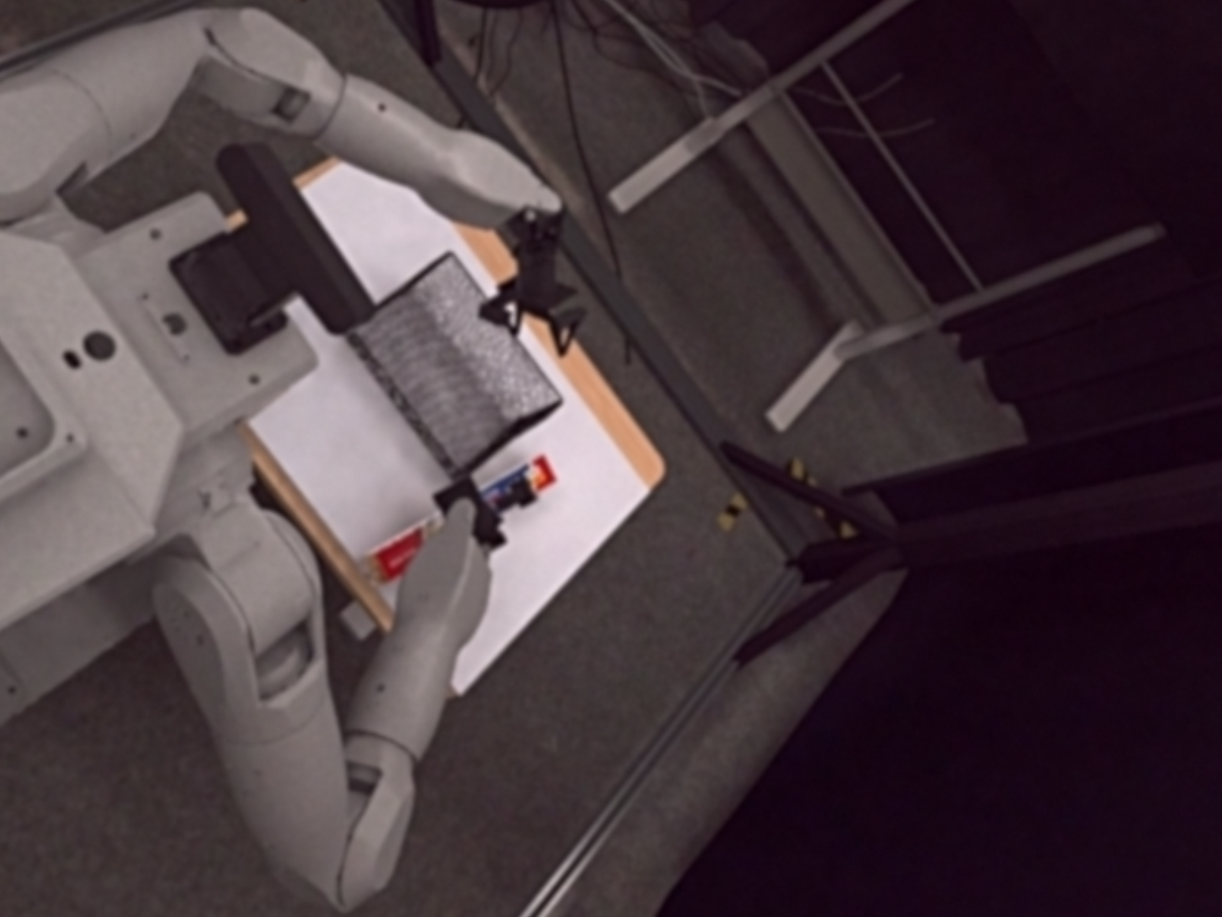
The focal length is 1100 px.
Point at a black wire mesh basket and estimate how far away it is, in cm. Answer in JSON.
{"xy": [515, 432], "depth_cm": 176.2}
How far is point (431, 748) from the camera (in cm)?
228.3
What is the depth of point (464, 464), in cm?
179.0
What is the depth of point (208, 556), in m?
0.929
